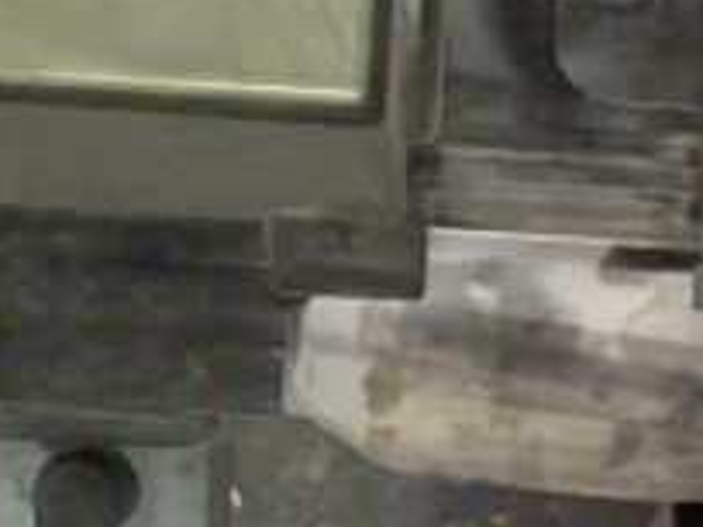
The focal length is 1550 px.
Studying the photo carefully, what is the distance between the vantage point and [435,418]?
0.537 meters

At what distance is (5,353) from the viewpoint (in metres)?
0.557

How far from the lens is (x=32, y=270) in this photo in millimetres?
559

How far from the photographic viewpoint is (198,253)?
1.826 ft

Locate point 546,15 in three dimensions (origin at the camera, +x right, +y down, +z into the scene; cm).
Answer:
(5.6, -7.2, 44.3)

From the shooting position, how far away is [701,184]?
1.336ft

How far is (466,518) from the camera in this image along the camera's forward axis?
4.015 feet

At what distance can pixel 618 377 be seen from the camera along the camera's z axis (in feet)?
1.720

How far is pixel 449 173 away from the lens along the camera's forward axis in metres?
0.411

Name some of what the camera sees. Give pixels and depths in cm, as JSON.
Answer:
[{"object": "small black switch handle", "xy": [84, 508], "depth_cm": 56.0}]
